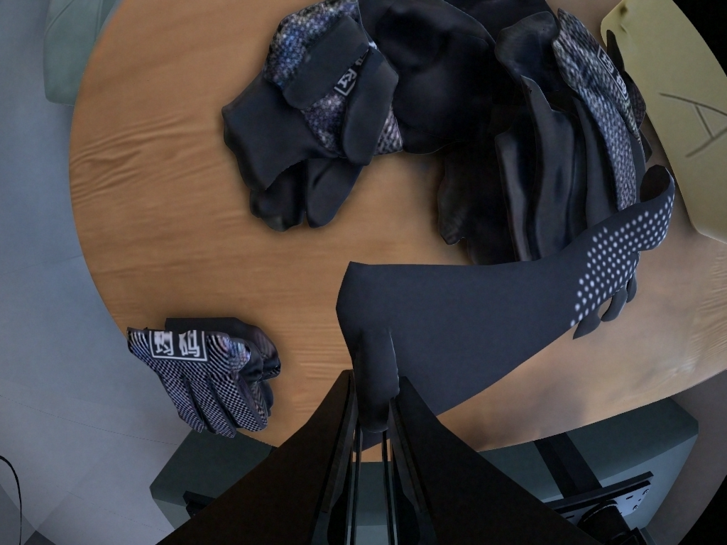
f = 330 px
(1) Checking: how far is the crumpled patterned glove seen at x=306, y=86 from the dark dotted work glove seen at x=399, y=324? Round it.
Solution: 17cm
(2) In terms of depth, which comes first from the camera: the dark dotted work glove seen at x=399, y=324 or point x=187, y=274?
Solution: the dark dotted work glove seen at x=399, y=324
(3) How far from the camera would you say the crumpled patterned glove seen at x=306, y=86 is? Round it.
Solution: 18cm
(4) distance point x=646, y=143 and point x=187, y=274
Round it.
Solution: 40cm
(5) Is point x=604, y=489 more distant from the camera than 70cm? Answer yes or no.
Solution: no
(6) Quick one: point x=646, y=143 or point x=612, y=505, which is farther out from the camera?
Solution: point x=612, y=505
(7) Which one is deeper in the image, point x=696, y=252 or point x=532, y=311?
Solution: point x=696, y=252
